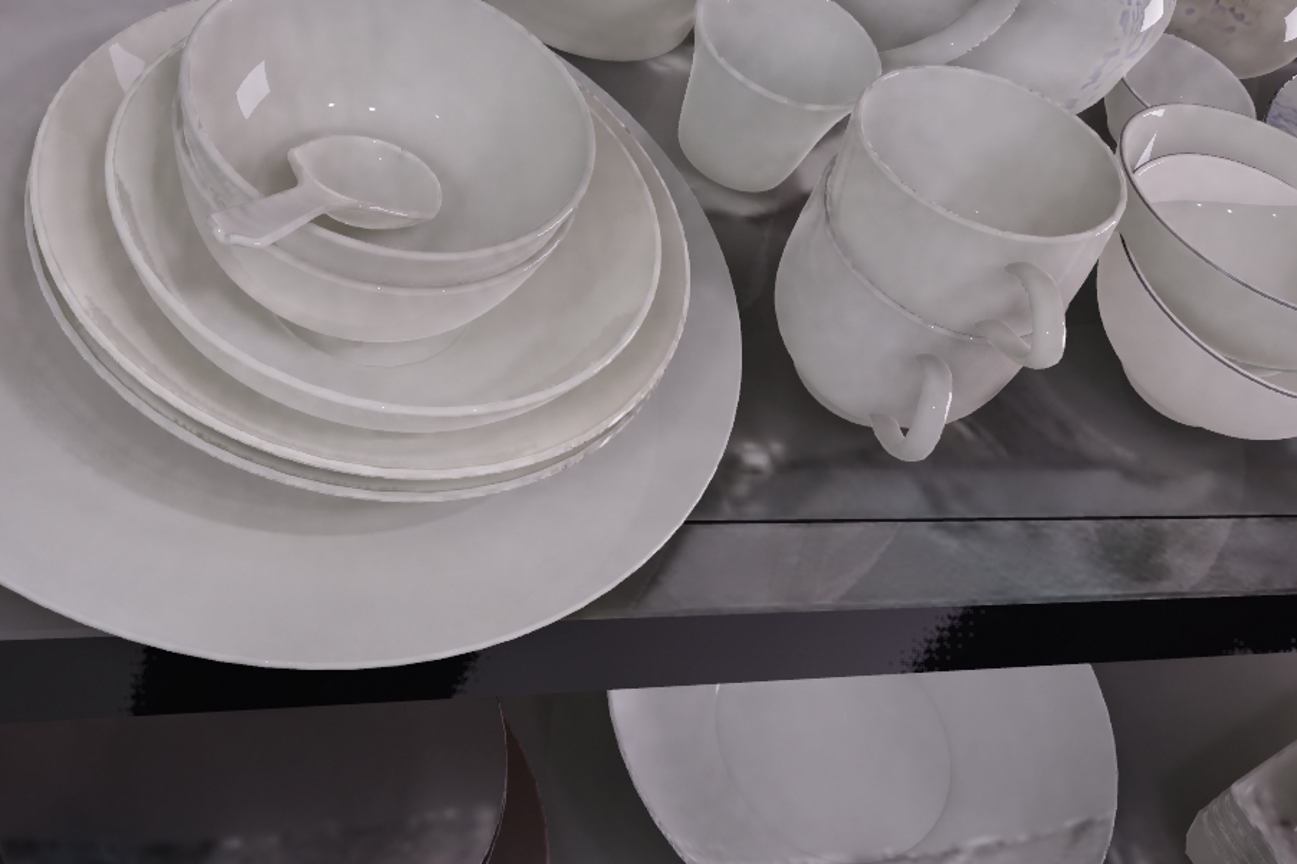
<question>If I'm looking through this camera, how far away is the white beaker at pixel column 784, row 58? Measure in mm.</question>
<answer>648 mm</answer>
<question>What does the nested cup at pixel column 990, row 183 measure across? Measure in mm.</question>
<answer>85 mm</answer>
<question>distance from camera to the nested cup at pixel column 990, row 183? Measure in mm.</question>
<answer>573 mm</answer>
